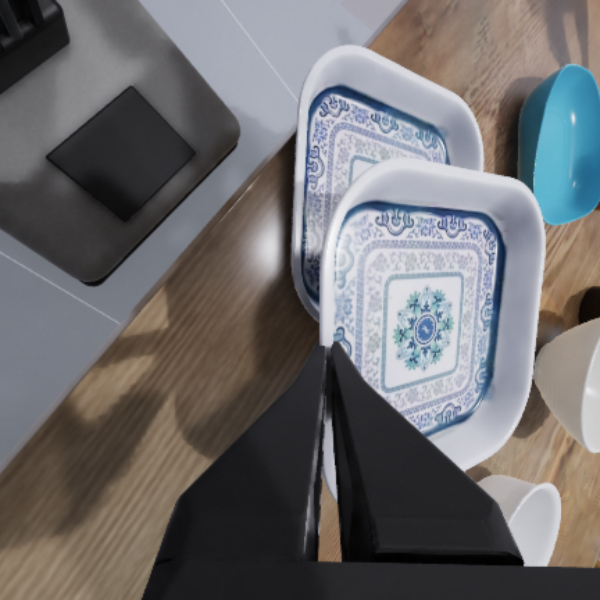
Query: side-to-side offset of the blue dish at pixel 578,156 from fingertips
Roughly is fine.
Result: right by 26 cm
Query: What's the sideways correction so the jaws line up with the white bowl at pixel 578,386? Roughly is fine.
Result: right by 23 cm
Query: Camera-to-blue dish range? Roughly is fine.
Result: 33 cm
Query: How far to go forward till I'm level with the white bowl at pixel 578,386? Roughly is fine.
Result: 11 cm
